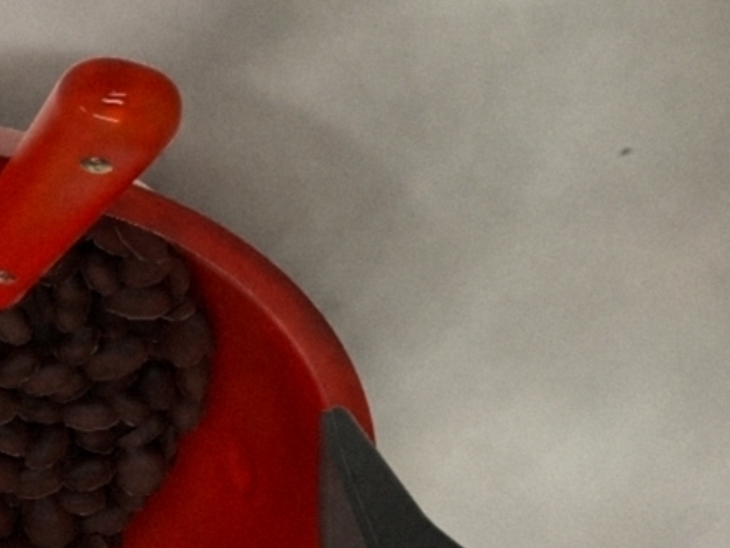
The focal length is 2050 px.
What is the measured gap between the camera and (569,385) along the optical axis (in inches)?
17.85

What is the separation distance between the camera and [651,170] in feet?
1.379

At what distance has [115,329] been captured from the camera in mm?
396

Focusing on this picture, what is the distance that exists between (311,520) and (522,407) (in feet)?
0.249

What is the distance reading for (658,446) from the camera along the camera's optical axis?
0.470m

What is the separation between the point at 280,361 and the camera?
385 millimetres

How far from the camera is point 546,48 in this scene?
397 mm

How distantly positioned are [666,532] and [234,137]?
15.8 centimetres

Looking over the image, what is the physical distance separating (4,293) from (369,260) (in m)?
0.106

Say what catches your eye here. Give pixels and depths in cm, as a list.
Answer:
- spoon (63, 176): 28.8 cm

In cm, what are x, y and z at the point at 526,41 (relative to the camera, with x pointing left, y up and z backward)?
(-3.1, 4.4, -39.5)

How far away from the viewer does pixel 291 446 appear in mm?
397

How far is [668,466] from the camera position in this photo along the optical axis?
0.475 m

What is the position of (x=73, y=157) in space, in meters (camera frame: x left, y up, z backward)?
(0.040, 0.016, -0.282)

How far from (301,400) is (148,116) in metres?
0.122
